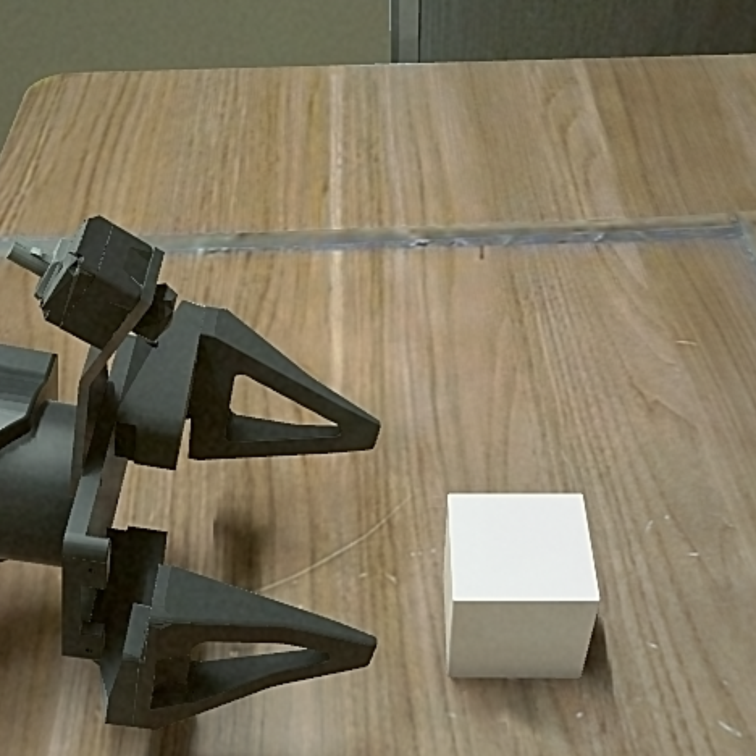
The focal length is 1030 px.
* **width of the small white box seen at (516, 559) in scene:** 6 cm
